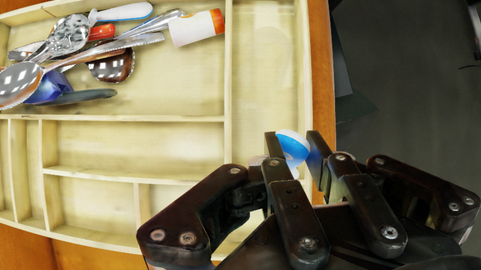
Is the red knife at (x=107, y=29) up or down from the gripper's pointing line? To aim directly at the red knife at (x=107, y=29), the end effector must shift, in its own frame, up.
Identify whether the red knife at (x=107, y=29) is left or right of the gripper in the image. Left, as far as I can tell.
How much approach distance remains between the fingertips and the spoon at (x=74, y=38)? 156 millimetres in the pointing direction.
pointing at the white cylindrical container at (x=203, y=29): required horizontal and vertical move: Shift it 69 millimetres to the left and 70 millimetres up.
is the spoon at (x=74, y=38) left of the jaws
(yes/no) yes
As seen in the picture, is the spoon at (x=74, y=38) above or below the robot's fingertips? The spoon at (x=74, y=38) appears above the robot's fingertips in the picture.
